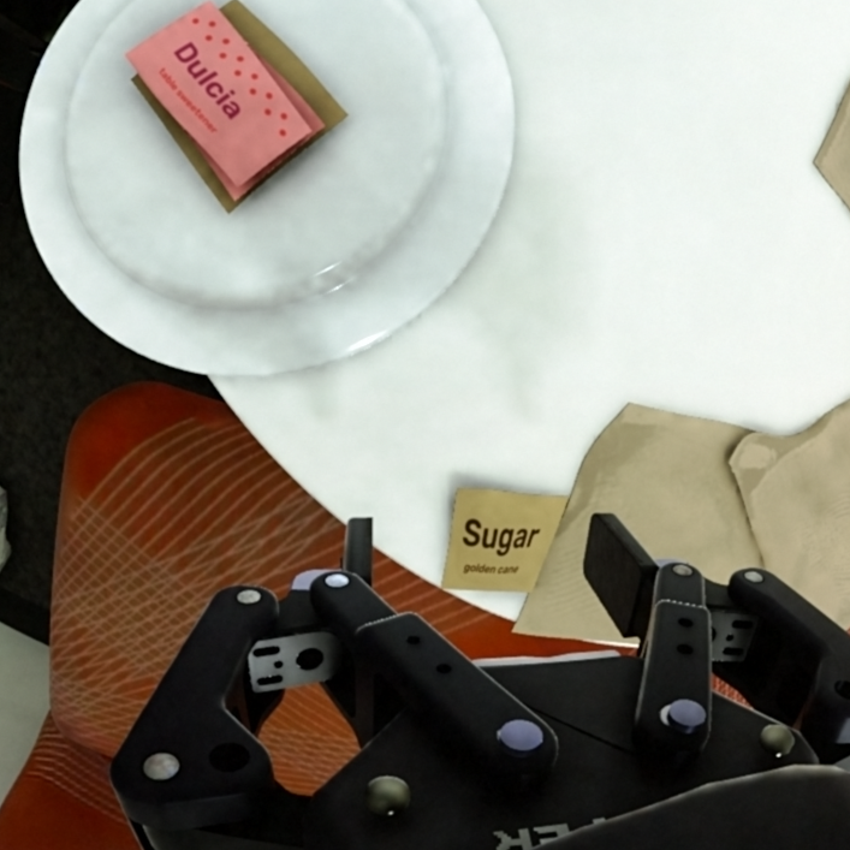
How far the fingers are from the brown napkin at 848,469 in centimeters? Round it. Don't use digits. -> twenty-one centimetres
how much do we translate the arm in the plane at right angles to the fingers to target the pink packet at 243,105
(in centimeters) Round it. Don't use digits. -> left: seven centimetres; up: thirteen centimetres
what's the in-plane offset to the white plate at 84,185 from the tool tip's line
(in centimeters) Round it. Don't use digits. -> left: thirteen centimetres; up: eleven centimetres
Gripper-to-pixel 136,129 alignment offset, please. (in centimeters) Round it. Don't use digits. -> left: eleven centimetres; up: thirteen centimetres
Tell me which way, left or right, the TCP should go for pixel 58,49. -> left
